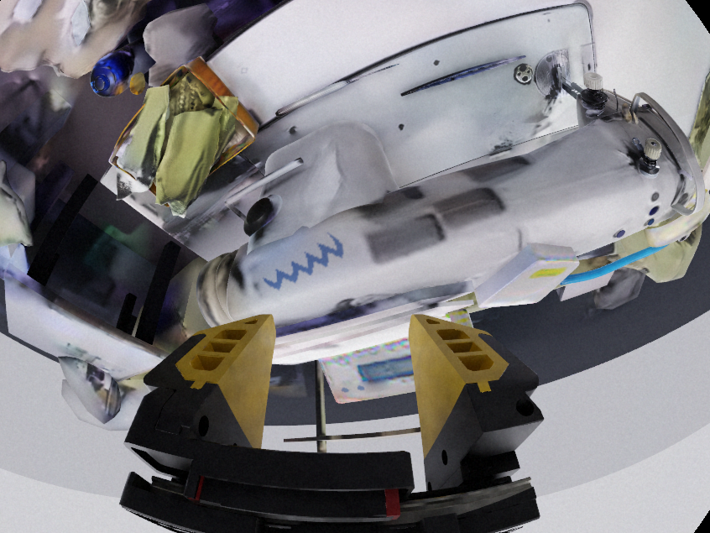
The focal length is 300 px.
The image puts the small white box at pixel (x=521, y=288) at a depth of 20cm.
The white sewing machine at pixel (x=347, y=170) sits 26cm from the camera.
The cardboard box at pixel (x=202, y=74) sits 24cm from the camera.
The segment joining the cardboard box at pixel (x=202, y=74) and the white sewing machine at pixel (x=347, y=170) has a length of 19cm.
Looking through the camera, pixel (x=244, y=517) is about 4cm away.
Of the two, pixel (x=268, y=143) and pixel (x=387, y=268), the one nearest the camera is pixel (x=387, y=268).
